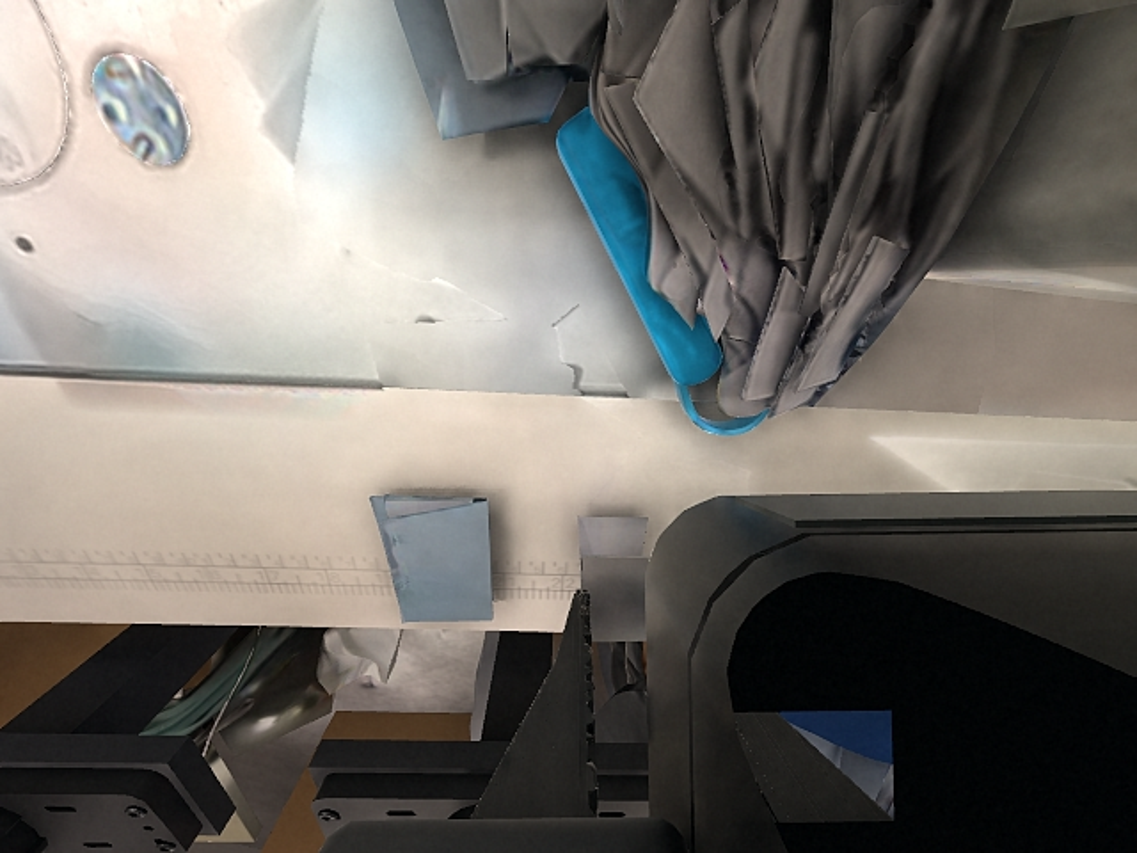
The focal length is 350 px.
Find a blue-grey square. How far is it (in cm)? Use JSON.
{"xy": [425, 581], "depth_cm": 14.0}
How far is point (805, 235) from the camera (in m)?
0.080
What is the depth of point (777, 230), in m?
0.079
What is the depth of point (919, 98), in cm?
6.4
